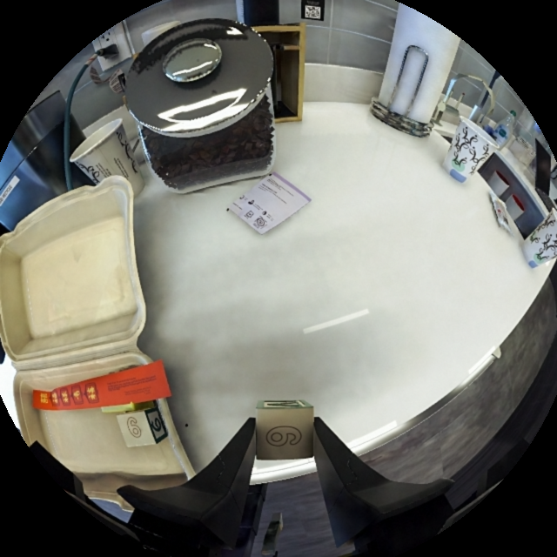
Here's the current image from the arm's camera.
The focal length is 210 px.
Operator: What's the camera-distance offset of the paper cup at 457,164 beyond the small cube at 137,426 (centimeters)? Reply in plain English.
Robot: Estimated 12.8 centimeters.
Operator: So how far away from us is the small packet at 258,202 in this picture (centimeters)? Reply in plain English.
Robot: 22.2 centimeters from the camera.
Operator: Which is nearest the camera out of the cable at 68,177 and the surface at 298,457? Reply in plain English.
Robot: The surface at 298,457 sits closer.
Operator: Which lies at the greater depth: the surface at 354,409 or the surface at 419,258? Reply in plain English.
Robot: The more distant is the surface at 419,258.
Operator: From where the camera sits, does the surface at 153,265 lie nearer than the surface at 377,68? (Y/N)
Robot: Y
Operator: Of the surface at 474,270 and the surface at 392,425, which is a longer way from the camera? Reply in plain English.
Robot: I think the surface at 474,270.
